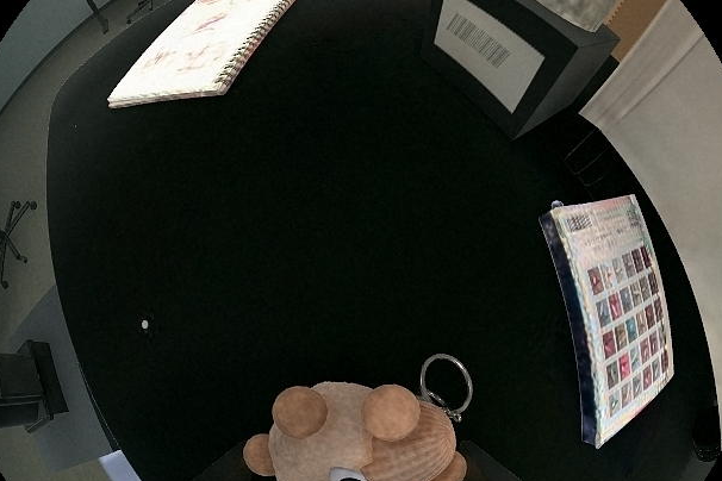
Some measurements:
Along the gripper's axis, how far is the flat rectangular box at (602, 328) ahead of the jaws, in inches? 1.0 inches forward.
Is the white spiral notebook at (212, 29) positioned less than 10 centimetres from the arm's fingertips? No.
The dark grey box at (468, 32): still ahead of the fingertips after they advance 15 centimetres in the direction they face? No.
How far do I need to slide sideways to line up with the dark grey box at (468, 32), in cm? It's 7.2 centimetres right.
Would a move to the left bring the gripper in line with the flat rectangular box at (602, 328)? No.
